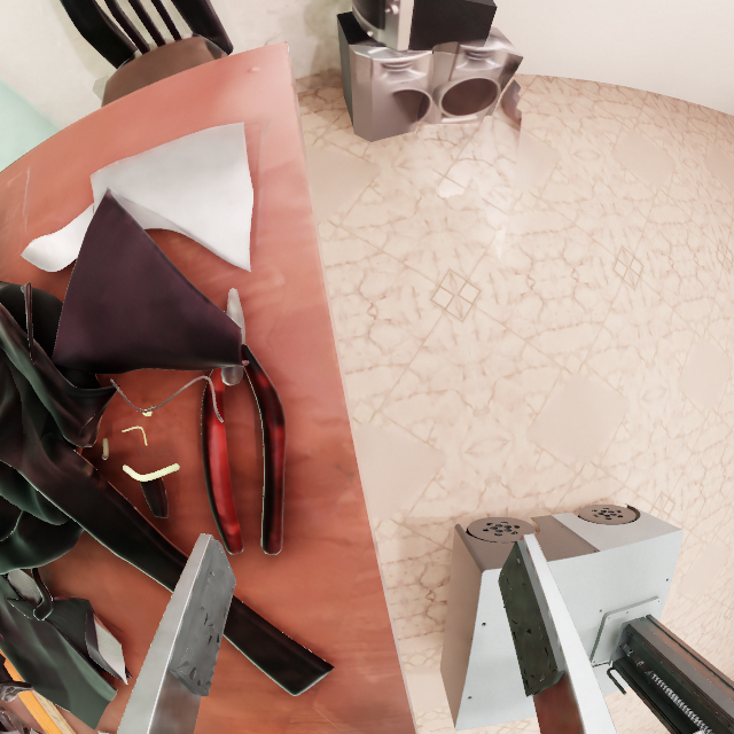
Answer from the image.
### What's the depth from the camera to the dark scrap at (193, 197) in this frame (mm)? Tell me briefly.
The camera is 186 mm from the dark scrap at (193, 197).

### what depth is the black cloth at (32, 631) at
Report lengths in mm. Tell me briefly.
I'd say 180 mm.

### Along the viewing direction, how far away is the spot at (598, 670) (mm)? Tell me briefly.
Maybe 639 mm.

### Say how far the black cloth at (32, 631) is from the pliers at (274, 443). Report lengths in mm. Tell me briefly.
I get 322 mm.

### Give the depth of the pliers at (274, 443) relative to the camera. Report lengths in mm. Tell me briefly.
Looks like 179 mm.

